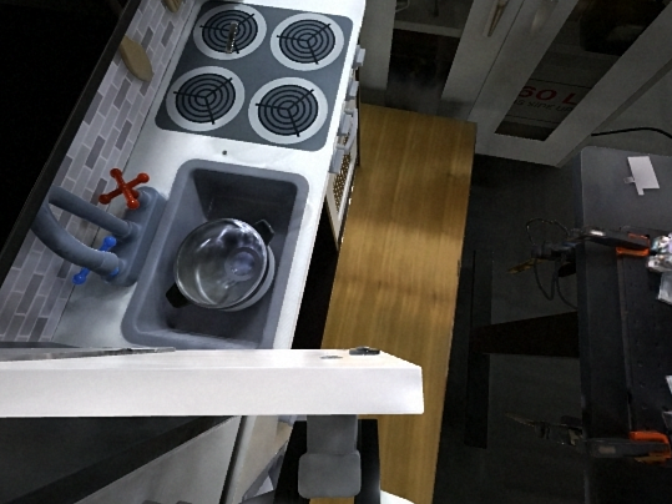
Depth of the microwave door located at (352,391) from the viewer (millimeters)? Format: JSON
=> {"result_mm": 68}
How far is the orange cross-shaped tap handle located at (141,179) from where the picture was taken (millimeters)? Format: JSON
=> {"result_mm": 419}
So how far away from us is the wooden spoon located at (131,59) in this picture (millimeters)? Format: JSON
=> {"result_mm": 459}
